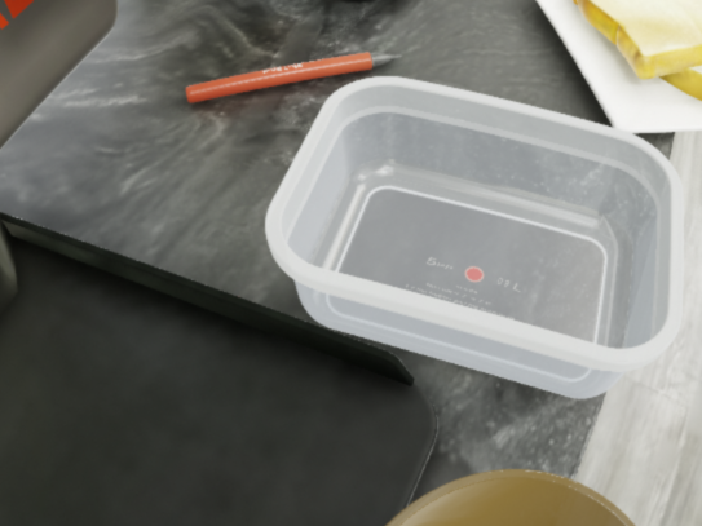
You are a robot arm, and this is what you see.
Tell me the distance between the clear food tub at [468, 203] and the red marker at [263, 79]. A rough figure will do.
16 cm
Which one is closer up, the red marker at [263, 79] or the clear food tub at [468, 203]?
The clear food tub
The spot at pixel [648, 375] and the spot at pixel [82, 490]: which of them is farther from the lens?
The spot at pixel [648, 375]
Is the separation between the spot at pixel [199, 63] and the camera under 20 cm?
No
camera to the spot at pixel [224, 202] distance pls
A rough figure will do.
36 cm
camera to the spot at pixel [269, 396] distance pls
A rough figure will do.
28 cm
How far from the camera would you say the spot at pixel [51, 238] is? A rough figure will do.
32 cm
